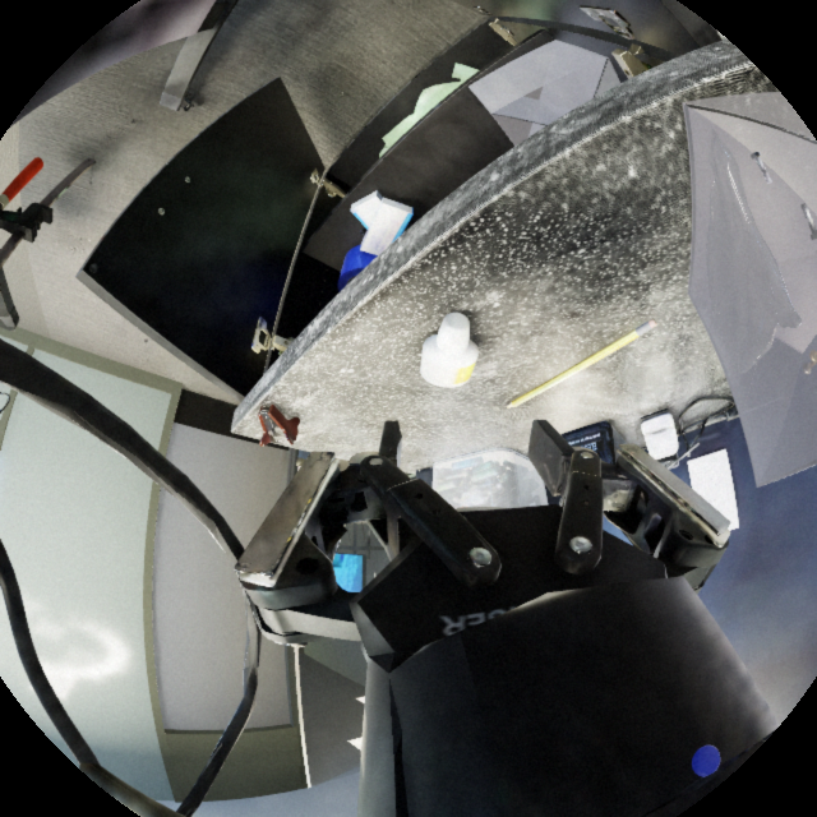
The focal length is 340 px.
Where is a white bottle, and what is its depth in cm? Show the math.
Location: (451, 370)
Edges: (421, 358), (474, 366)
Apparent span = sqrt((474 - 421)^2 + (366 - 358)^2) = 54 px
Physical span ≈ 4.1 cm
Depth = focal length * physical span / apparent span = 340 * 4.1 / 54 = 25.8 cm
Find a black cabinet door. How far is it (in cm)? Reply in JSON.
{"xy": [187, 267], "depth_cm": 32.2}
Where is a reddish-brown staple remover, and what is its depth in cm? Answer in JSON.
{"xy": [290, 429], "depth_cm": 37.6}
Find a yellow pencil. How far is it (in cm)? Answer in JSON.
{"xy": [632, 337], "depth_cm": 23.1}
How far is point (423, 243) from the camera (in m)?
0.18
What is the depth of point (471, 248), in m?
0.17
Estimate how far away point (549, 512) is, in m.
0.09
